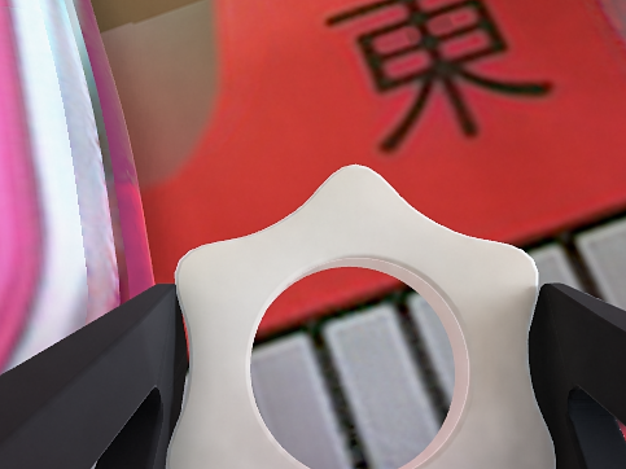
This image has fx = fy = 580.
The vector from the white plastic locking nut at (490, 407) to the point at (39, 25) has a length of 5.6 inches.
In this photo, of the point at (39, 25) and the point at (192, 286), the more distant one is the point at (39, 25).
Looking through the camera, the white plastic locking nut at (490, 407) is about 3.0 inches away.
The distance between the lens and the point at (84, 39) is 6.3 inches.
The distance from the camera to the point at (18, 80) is 5.5 inches.
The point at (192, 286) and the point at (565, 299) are 1.9 inches apart.
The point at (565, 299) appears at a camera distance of 2.9 inches.
